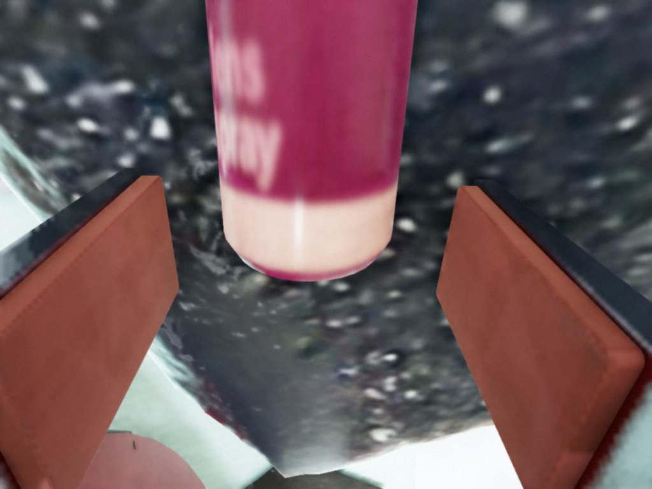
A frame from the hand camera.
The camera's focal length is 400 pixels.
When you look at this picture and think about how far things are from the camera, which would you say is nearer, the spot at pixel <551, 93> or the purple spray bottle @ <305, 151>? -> the purple spray bottle @ <305, 151>
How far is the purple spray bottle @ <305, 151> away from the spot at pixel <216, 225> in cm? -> Straight line: 4.5 centimetres.
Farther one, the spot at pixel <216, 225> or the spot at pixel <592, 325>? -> The spot at pixel <216, 225> is farther.
